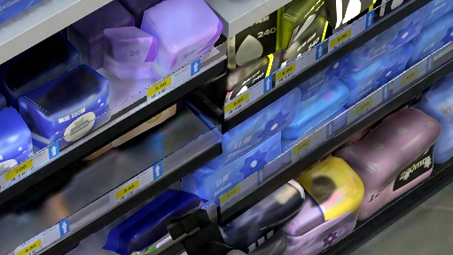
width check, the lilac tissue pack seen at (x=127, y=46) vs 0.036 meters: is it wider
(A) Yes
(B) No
(A)

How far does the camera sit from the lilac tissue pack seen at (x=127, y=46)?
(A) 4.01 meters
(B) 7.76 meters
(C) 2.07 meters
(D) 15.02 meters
(C)

